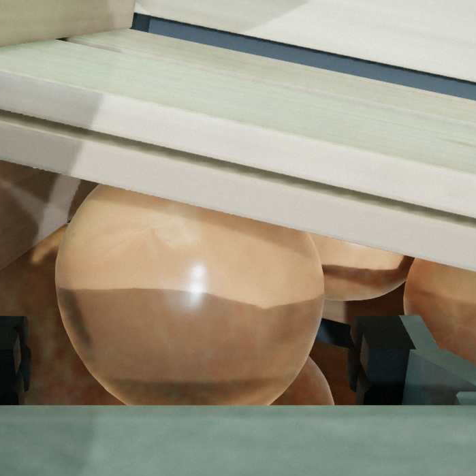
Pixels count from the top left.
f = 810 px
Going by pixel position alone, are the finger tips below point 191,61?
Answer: Yes.
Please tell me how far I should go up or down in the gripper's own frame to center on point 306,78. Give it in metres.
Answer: A correction of 0.048 m up.
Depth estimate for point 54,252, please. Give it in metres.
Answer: I'd estimate 0.229 m.
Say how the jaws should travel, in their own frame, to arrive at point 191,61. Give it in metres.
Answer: Move 0.001 m right, 0.055 m up and 0.043 m forward.
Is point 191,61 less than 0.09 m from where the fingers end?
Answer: yes
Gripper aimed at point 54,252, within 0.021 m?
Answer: no
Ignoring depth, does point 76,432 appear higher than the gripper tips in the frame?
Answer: No.
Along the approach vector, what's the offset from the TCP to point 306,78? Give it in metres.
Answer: Close to 0.052 m.
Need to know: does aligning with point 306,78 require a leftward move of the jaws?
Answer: no
